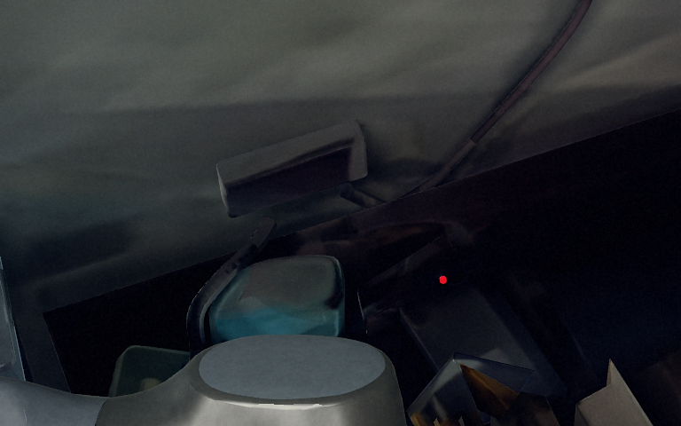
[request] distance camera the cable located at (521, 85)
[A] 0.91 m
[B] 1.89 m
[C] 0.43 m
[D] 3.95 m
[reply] B
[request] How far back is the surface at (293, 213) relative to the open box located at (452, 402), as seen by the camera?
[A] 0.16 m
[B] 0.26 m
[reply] B
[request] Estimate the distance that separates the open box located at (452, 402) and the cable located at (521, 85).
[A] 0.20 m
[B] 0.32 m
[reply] B
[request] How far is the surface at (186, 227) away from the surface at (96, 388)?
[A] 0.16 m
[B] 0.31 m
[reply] A
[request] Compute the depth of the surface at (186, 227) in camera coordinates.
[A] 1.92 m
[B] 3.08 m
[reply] A
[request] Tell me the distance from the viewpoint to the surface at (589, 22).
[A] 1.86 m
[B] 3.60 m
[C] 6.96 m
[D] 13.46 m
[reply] A
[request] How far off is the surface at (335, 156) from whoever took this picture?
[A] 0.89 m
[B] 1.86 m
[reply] B
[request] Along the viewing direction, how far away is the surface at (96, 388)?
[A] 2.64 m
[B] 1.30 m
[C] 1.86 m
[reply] C
